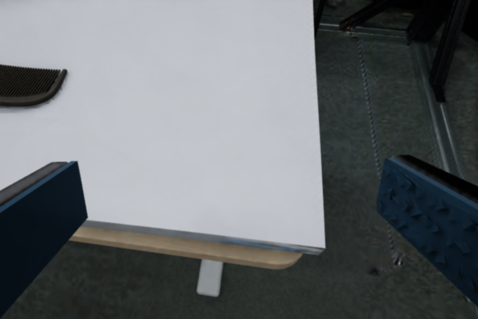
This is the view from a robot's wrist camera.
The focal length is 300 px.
[INFO] shift to point the fingers at the dark brown comb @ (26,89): left: 184 mm, up: 15 mm
[INFO] shift to point the fingers at point (235,84): right: 11 mm, up: 19 mm
[INFO] gap fingertips point (87,112): 218 mm
